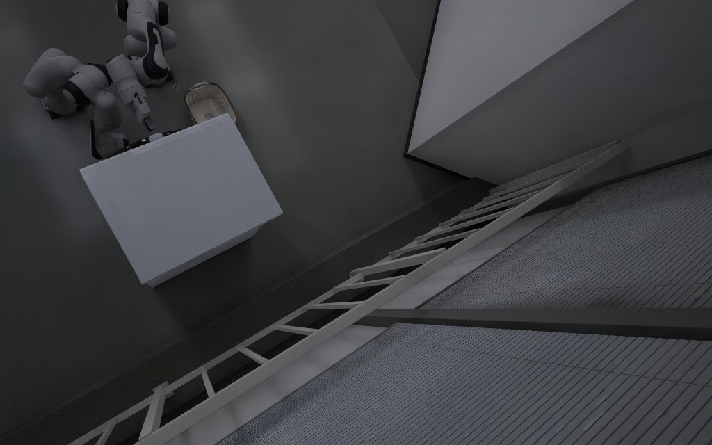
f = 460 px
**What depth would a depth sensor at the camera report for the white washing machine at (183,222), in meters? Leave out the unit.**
1.77

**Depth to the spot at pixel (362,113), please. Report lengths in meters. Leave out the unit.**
3.12

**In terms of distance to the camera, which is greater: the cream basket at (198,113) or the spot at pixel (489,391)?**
cream basket at (198,113)

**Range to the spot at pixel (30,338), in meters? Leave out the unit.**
2.24

